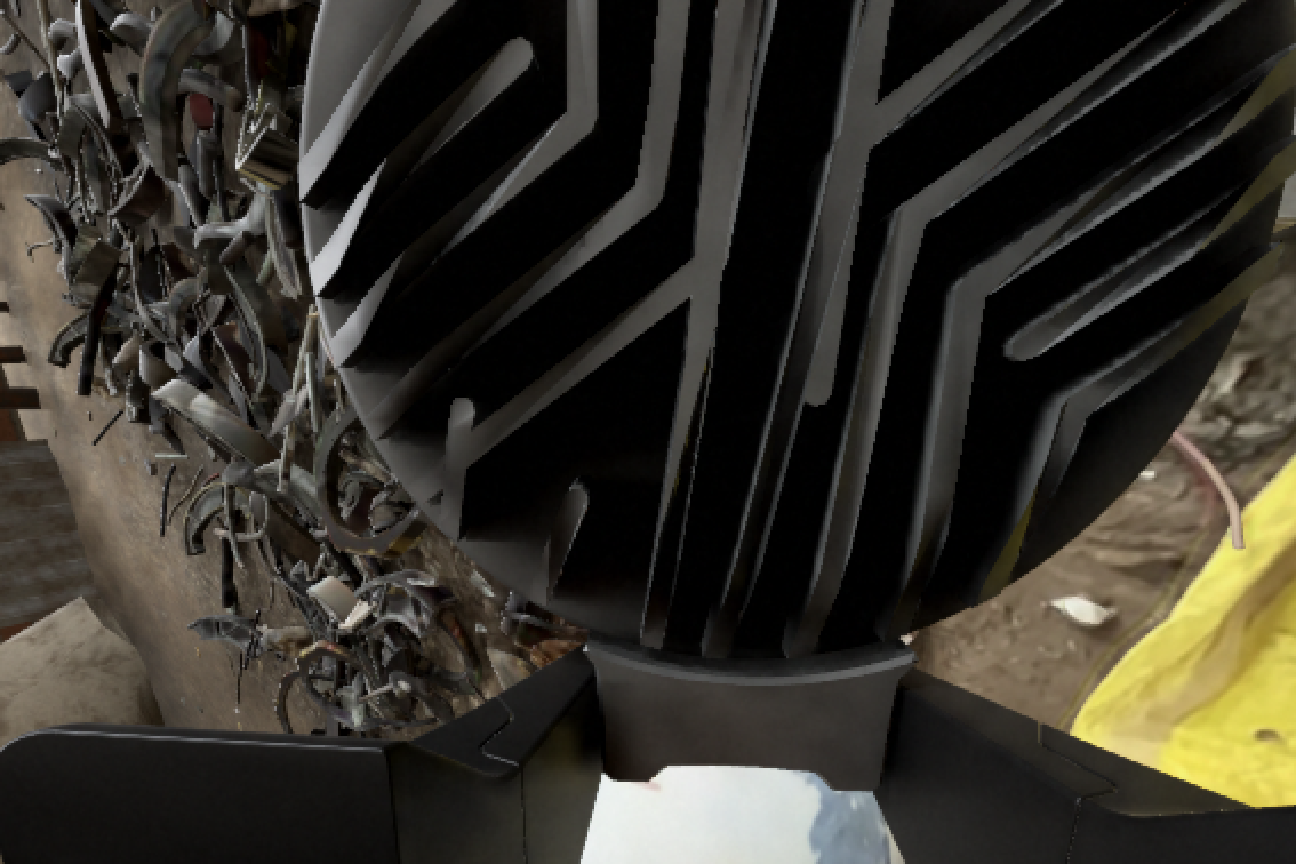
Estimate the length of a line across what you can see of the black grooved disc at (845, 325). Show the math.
Physical size ≈ 11.0 cm
Endpoints: (322, 325), (1238, 325)
Size in pixels = 1238 − 322 = 916 px
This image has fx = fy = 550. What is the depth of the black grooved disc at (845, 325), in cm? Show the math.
Depth = focal length × physical size ÷ size in pixels = 550 × 11.0 ÷ 916 = 6.6 cm
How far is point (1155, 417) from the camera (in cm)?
7.2
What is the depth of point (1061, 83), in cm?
6.4
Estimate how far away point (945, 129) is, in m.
0.066
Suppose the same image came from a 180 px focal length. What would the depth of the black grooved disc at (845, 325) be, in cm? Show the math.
Depth = focal length × physical size ÷ size in pixels = 180 × 11.0 ÷ 916 = 2.2 cm
